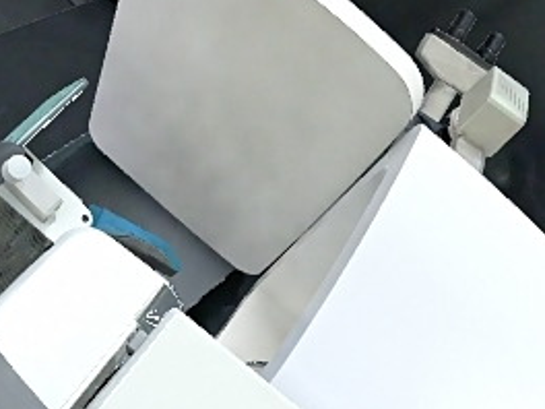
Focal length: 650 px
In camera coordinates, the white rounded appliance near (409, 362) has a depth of 351 millimetres.
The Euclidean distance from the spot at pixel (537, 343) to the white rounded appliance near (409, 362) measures 107 millimetres.
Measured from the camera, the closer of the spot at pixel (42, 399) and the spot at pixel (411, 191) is the spot at pixel (42, 399).
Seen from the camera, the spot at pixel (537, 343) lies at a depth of 395 millimetres.
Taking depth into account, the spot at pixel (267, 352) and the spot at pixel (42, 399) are 531 millimetres apart.
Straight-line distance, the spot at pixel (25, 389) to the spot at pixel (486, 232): 328 millimetres.
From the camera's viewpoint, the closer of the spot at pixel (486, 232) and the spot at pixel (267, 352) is the spot at pixel (486, 232).
